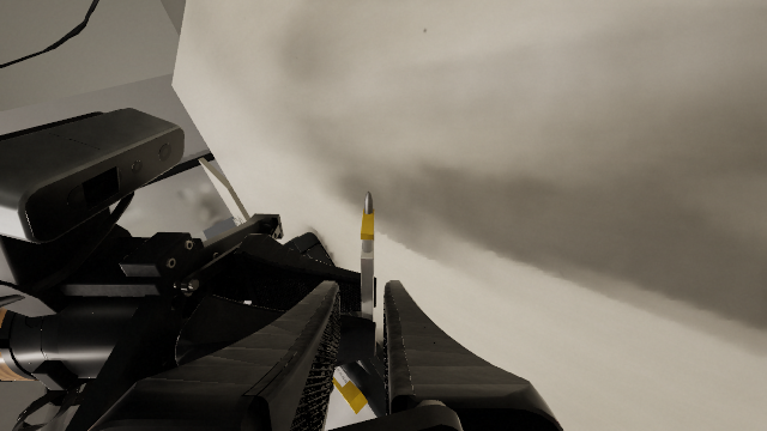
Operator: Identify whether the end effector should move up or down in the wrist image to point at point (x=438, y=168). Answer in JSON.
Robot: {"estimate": "up"}
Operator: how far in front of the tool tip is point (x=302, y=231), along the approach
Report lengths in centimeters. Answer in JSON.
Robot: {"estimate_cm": 28.0}
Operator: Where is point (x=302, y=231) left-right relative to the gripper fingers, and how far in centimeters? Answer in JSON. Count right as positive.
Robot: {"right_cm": -11.1}
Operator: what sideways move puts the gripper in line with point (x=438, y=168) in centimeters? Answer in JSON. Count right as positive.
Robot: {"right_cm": 3.3}
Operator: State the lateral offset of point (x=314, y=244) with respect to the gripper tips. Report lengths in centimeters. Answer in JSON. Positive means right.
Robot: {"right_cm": -7.9}
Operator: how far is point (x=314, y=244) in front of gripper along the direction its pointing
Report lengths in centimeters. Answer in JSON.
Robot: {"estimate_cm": 22.2}
